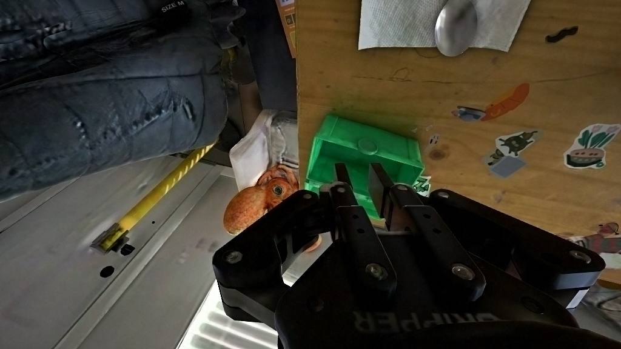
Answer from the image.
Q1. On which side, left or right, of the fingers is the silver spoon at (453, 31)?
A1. right

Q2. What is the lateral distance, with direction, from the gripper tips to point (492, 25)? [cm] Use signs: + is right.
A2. +13.6

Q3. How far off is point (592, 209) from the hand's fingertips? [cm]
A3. 38.0

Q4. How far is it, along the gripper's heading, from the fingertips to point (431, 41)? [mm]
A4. 125

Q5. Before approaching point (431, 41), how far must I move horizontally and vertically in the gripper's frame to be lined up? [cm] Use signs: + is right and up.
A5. +9.0, +9.3

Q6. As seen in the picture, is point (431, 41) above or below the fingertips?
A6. above

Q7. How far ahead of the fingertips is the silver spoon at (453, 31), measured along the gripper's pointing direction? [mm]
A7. 114

